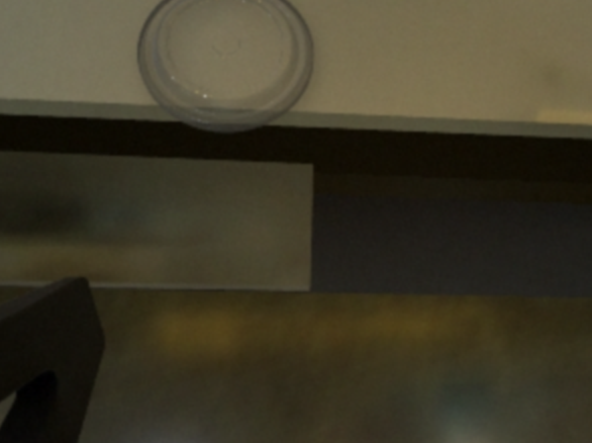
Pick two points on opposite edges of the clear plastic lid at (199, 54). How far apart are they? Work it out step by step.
Physical size ≈ 9.2 cm
Opposite edges: (137, 54), (312, 54)
Size in the image = 312 − 137 = 175 px
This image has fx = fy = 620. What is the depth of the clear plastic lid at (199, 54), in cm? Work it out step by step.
Distance from the camera = focal length × physical size ÷ size in the image = 620 × 9.2 ÷ 175 = 32.6 cm
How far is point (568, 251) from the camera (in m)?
0.86
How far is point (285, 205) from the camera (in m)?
0.45
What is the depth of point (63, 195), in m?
0.43
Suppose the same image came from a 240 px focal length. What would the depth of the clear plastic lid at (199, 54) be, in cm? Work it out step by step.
Distance from the camera = focal length × physical size ÷ size in the image = 240 × 9.2 ÷ 175 = 12.6 cm
